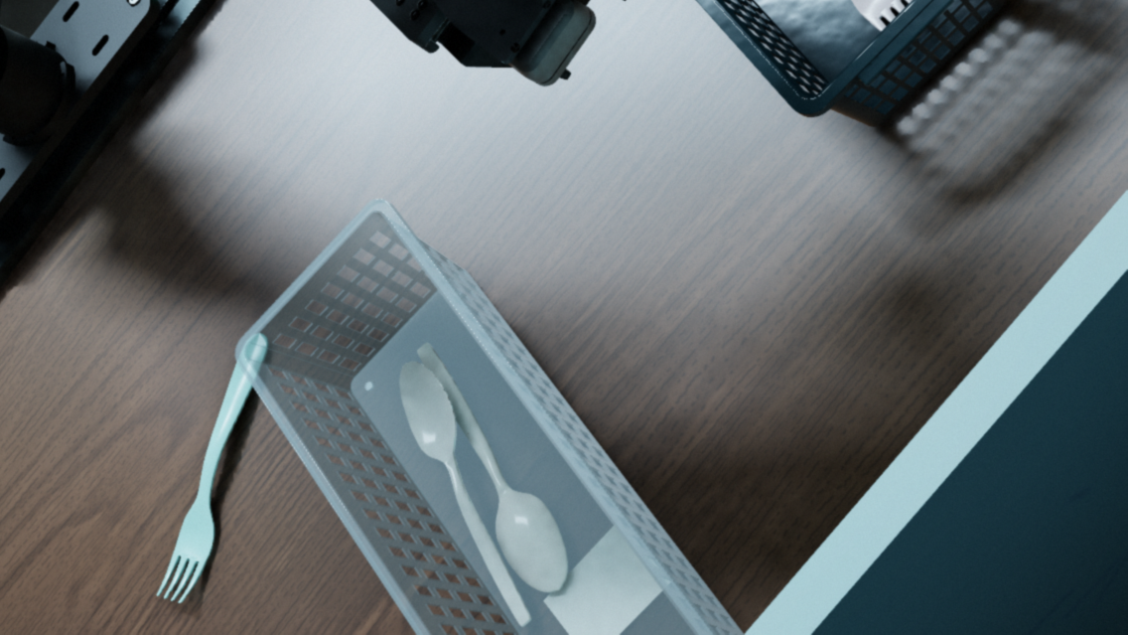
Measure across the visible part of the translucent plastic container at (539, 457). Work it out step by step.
Actual size ≈ 13.7 cm
Edges: (368, 561), (570, 407)
Size in pixels = √((570 − 368)² + (561 − 407)²) = 254 px
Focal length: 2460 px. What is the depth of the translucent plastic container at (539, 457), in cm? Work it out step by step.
Depth = focal length × actual size ÷ size in pixels = 2460 × 13.7 ÷ 254 = 132.7 cm
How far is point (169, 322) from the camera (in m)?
1.52
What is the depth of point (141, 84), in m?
1.58
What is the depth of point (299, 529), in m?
1.42
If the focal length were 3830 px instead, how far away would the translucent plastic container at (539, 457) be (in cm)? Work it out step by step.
Depth = focal length × actual size ÷ size in pixels = 3830 × 13.7 ÷ 254 = 206.6 cm
